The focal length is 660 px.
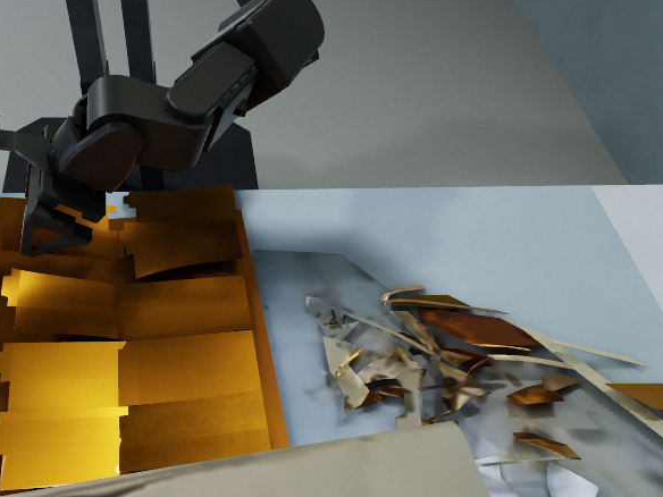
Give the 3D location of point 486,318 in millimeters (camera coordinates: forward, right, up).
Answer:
(857, 204, -92)

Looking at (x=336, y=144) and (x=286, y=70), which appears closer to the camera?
(x=286, y=70)

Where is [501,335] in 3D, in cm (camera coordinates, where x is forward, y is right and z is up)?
(82.8, 21.6, -11.0)

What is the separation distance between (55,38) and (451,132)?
1460 millimetres

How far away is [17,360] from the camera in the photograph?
703 mm

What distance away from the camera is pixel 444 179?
2.172 metres

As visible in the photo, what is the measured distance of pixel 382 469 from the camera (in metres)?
0.559

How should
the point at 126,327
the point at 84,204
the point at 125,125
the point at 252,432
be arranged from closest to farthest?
the point at 125,125 → the point at 84,204 → the point at 252,432 → the point at 126,327

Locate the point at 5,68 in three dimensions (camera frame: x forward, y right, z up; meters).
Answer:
(2.247, -1.098, 0.604)

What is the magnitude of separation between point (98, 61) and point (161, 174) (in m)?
0.310

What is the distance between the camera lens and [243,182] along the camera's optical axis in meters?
1.698

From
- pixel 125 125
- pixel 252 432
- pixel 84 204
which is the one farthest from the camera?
pixel 252 432

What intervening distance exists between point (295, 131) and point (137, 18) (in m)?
1.024

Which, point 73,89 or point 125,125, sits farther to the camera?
point 73,89

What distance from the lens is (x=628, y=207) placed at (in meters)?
1.054

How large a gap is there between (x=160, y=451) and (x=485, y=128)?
6.457 ft

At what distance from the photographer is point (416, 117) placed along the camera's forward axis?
7.795 feet

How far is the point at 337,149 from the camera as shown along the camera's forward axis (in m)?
2.202

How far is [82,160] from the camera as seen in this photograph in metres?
0.619

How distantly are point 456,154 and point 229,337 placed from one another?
1643 millimetres

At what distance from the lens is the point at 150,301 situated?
0.797m

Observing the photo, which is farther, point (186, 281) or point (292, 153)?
point (292, 153)

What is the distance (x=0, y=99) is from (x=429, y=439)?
204.4 centimetres
